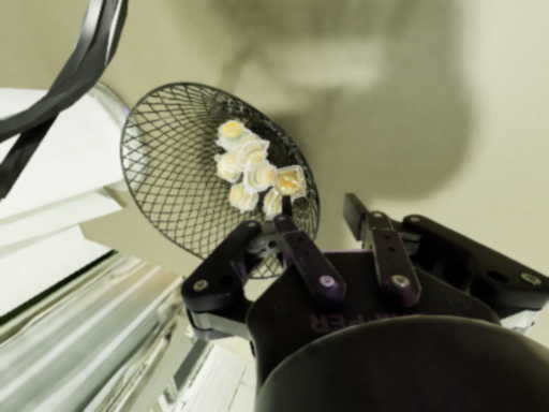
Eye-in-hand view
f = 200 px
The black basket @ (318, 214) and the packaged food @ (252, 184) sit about 0.111 m from each other.
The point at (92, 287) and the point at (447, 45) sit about 0.781 m from each other.
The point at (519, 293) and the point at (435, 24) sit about 0.209 m from each other.
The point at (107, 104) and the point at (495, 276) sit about 0.426 m from each other.
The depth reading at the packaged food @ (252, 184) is 0.241 m.
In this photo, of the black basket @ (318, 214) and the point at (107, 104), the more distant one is the point at (107, 104).
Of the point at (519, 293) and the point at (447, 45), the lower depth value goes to the point at (519, 293).
